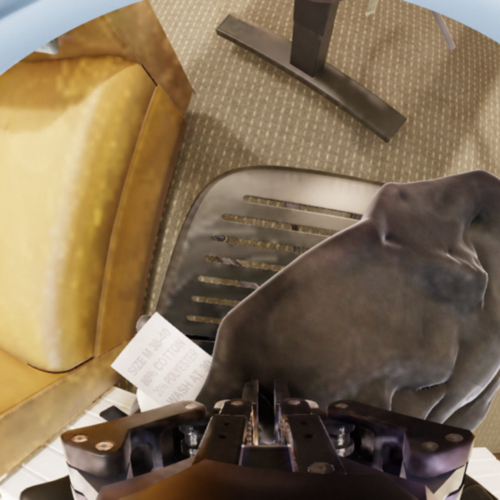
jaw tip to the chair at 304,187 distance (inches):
10.7
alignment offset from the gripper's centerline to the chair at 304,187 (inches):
1.8 right and 7.0 up
